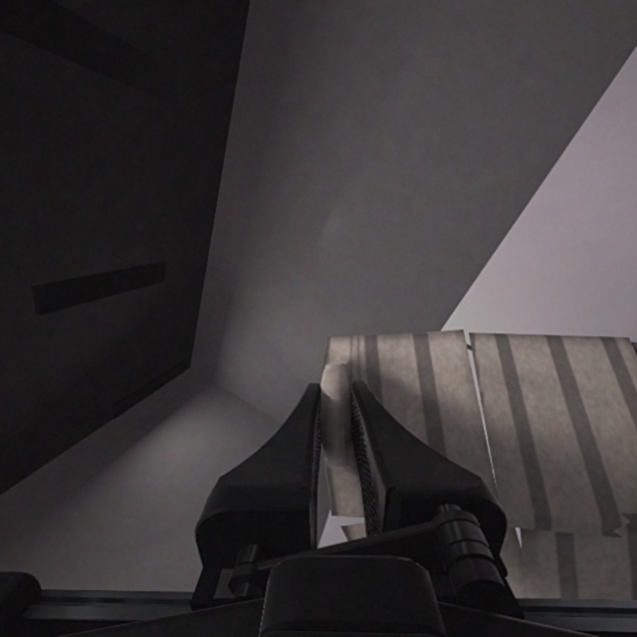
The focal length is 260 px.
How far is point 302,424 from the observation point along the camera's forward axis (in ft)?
0.288

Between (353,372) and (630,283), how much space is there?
1.421 ft

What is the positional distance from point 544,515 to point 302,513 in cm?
12.2

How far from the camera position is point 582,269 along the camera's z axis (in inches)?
13.61

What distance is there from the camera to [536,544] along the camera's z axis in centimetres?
11.2

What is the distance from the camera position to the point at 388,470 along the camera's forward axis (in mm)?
60

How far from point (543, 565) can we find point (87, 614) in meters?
0.160

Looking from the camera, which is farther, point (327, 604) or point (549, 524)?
point (549, 524)

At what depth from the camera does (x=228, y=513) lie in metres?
0.052

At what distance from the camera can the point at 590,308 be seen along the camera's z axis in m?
0.356

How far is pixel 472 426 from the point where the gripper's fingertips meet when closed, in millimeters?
66

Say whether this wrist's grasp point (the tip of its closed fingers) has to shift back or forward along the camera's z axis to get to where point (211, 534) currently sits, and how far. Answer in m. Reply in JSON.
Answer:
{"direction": "back", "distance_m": 0.071}

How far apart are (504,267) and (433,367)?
32.6 cm

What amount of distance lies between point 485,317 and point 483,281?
0.056 m

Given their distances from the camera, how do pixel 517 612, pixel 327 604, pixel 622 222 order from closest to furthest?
1. pixel 327 604
2. pixel 517 612
3. pixel 622 222

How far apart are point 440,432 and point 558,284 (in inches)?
14.51

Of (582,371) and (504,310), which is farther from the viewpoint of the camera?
(504,310)

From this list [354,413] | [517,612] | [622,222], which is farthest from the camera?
[622,222]

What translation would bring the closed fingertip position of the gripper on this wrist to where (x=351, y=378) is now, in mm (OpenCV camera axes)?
(8, -8, 6)

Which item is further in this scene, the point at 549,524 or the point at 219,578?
the point at 549,524

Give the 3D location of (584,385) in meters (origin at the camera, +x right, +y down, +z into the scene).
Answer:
(0.130, 0.033, 0.129)

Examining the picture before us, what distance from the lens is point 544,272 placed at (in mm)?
360

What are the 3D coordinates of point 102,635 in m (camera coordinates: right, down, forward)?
(-0.034, 0.050, 0.042)

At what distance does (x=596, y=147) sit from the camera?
12.06 inches

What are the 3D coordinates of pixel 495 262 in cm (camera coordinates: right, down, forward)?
(25.0, -8.0, 37.5)

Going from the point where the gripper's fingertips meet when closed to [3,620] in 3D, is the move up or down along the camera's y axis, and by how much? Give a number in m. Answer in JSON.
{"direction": "down", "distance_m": 0.022}

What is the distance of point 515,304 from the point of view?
38.4 centimetres
